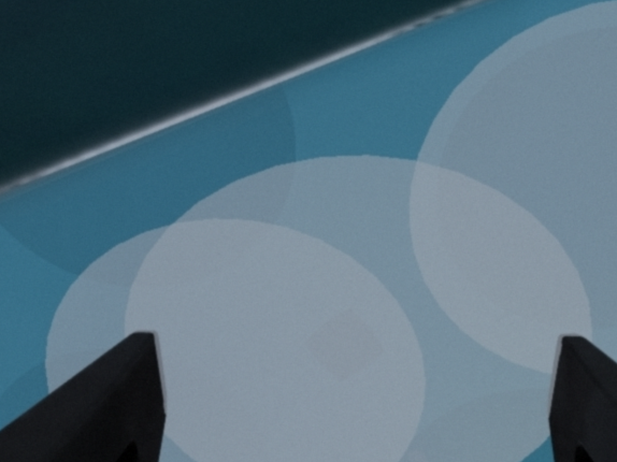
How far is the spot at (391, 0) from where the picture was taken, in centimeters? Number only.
3.3
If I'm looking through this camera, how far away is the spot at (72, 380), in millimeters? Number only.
97
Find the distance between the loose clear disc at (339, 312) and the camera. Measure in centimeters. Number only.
10.9
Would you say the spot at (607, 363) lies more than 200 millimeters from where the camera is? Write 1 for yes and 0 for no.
0
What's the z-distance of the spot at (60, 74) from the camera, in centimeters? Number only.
3.5
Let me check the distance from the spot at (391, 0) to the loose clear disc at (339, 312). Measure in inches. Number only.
3.1
